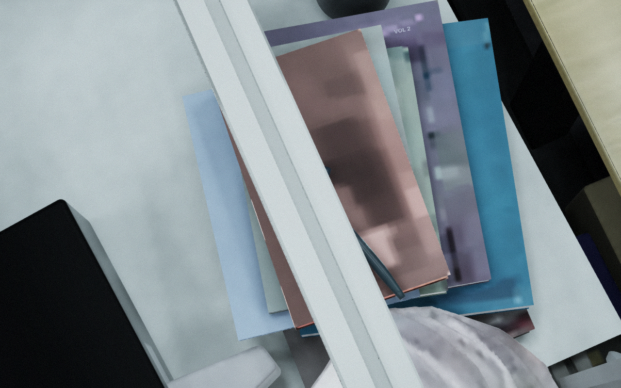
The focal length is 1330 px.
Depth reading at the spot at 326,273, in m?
about 0.71 m
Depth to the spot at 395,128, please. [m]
about 1.15 m
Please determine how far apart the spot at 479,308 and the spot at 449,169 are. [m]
about 0.13 m
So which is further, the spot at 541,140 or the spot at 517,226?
the spot at 541,140
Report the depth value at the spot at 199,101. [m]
about 1.20 m
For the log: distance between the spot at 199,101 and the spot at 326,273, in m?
about 0.52 m
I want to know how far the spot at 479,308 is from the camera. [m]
about 1.21 m
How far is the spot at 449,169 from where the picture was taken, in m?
about 1.22 m
